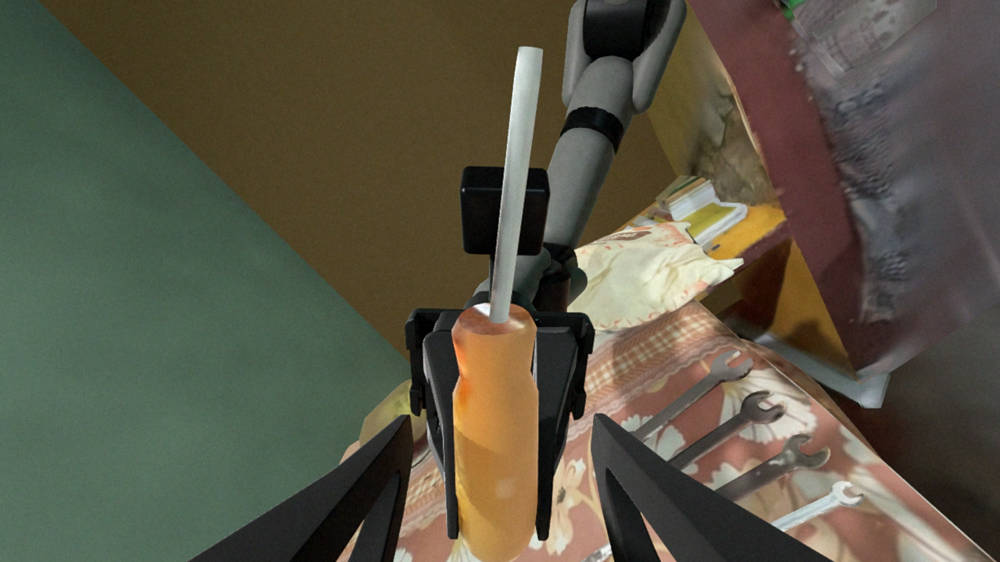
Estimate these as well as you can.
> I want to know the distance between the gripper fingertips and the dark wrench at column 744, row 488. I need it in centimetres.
20.9 cm
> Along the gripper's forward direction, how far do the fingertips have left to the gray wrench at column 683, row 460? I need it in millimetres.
114 mm
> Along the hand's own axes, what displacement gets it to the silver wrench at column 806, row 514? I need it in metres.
0.166 m to the right / 0.108 m down / 0.053 m forward
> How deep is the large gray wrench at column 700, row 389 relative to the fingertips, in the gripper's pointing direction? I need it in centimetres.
16.1 cm
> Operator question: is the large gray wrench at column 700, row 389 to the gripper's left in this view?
nope
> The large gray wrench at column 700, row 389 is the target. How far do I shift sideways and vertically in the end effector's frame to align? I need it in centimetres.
16.5 cm to the right / 10.8 cm down
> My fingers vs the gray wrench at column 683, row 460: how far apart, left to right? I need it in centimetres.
13.3 cm to the right
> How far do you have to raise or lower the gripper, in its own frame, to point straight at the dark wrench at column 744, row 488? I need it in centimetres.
12.0 cm down
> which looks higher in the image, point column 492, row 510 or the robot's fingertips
the robot's fingertips
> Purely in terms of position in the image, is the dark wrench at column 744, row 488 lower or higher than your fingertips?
lower
